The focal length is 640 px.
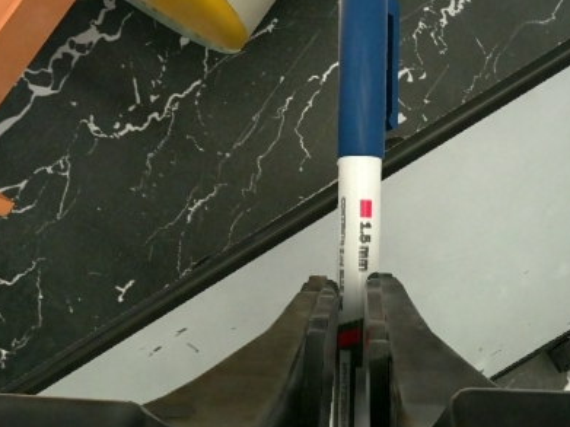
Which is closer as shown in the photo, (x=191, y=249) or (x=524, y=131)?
(x=524, y=131)

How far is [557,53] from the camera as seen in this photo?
7.67 inches

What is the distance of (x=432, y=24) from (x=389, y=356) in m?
0.345

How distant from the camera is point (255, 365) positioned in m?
0.091

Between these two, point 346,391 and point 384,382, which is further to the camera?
point 346,391

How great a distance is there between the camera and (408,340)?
100 millimetres

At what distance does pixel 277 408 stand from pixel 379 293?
0.051 meters

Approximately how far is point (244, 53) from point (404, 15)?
4.16 inches

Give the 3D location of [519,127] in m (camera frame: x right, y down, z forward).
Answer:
(0.081, -0.030, 0.213)

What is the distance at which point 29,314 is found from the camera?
0.428 m

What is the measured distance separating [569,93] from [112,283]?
0.306 meters

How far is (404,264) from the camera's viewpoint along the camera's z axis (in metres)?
0.247

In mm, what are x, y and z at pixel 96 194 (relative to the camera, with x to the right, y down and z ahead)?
(-119, -12, 425)

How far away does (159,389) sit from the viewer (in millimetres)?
250

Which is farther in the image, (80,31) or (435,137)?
(80,31)

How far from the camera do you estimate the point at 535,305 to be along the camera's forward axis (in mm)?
312

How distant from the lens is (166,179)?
1.374 ft
